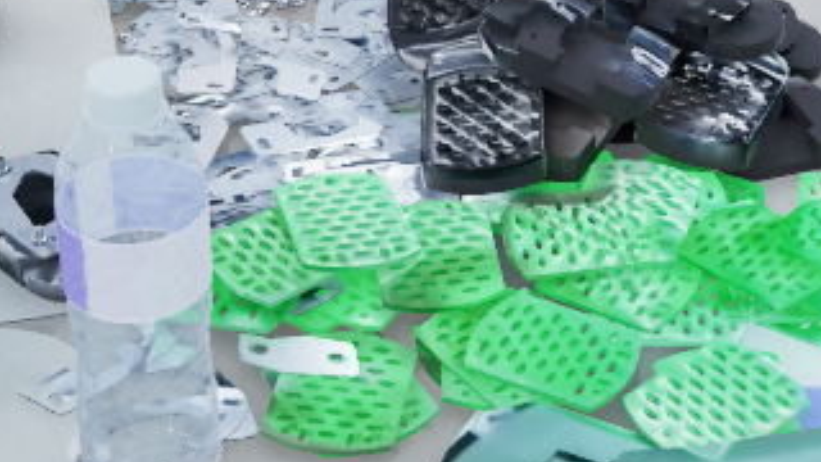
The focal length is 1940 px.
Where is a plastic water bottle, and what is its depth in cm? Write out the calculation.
Position in the image: (114, 281)
Opposite edges: (69, 321), (210, 310)
Size in the image = √((210 - 69)² + (321 - 310)²) = 141 px
Actual size ≈ 5.7 cm
Depth = focal length · actual size / size in the image = 1940 · 5.7 / 141 = 78.4 cm
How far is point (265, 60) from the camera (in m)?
1.139
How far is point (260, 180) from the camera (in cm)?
103.9
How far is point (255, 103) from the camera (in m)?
1.111
